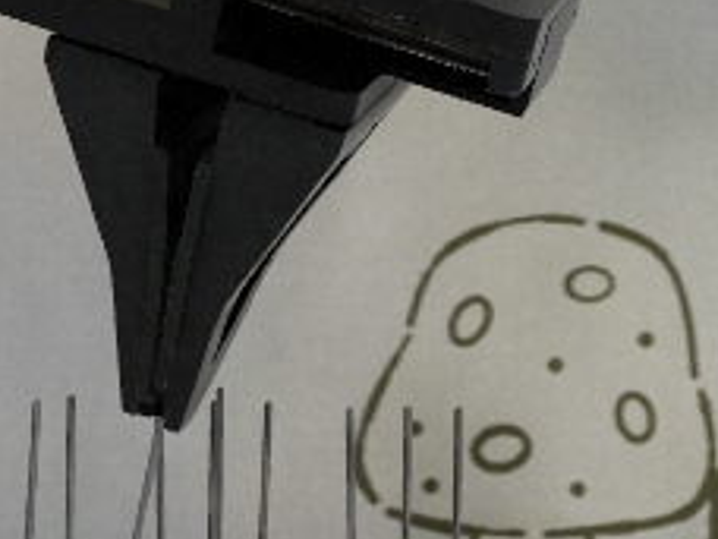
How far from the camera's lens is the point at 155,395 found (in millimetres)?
464

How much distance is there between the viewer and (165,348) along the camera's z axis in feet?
1.47

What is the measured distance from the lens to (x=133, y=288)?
1.452ft

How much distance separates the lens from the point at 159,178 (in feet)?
1.40

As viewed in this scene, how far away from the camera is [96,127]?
0.42 meters

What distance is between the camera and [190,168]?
468 millimetres

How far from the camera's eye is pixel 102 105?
419 millimetres

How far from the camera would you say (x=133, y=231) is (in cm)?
43.4

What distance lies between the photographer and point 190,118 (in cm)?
43.4
